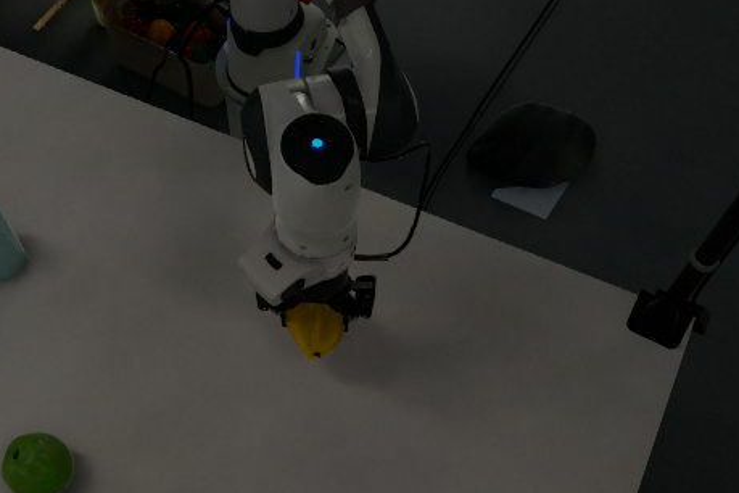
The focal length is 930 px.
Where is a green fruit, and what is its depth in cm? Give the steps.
Pixel: (34, 455)
Opposite edges: (1, 467), (74, 467)
Size in the image = 74 - 1 = 73 px
True size ~ 8.3 cm
Depth = focal length * true size / size in the image = 930 * 8.3 / 73 = 105.7 cm
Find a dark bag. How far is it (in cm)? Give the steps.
Pixel: (506, 149)
Opposite edges: (481, 132), (590, 159)
Size in the image = sqrt((590 - 481)**2 + (159 - 132)**2) = 112 px
True size ~ 28.1 cm
Depth = focal length * true size / size in the image = 930 * 28.1 / 112 = 233.3 cm
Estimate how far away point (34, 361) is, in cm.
123.5
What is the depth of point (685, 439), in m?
2.02
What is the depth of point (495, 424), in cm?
120.7
